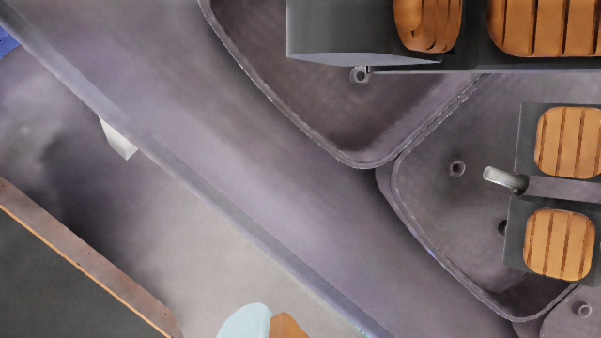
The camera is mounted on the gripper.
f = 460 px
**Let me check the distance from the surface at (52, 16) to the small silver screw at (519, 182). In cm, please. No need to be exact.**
14 centimeters.

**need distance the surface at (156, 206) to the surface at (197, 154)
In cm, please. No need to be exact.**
77 centimeters.

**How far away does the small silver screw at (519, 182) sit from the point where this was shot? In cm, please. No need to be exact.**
13 centimeters.

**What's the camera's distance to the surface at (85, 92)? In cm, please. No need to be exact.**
13 centimeters.

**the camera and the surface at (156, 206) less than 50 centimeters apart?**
No.

